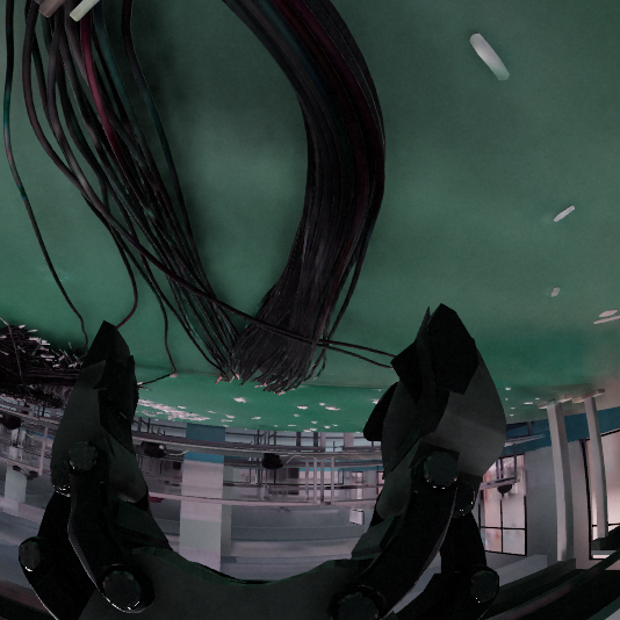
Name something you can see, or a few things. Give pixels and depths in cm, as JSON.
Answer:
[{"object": "whitish strip", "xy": [502, 73], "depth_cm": 10.9}]

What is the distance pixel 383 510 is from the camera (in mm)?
93

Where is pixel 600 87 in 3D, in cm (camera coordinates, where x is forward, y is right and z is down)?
(10.5, 13.1, -9.5)

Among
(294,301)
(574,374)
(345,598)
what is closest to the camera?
(345,598)

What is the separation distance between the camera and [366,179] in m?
0.114

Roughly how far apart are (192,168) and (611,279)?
347mm

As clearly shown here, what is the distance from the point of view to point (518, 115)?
0.420 ft

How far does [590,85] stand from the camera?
4.15 inches

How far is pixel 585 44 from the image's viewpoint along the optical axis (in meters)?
0.089

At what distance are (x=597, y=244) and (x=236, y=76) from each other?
261 mm

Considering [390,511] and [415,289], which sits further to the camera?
[415,289]

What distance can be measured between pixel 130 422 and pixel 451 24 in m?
0.172

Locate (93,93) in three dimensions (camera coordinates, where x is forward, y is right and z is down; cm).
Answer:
(8.5, -6.7, -6.6)

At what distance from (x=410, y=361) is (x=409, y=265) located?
6.46 inches

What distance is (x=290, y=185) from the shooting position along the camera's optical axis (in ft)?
0.571

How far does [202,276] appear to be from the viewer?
0.230 m

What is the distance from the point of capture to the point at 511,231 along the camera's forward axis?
0.667ft

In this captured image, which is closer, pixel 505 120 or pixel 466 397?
pixel 466 397
